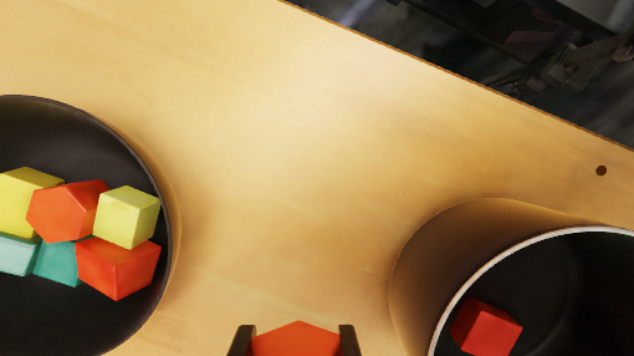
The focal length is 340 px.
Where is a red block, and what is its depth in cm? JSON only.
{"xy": [106, 271], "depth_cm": 22.4}
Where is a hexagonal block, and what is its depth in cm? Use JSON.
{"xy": [45, 210], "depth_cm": 22.4}
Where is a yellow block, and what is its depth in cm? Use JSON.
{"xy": [119, 215], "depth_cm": 23.3}
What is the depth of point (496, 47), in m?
0.867
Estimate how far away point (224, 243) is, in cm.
27.7
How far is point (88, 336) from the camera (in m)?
0.239
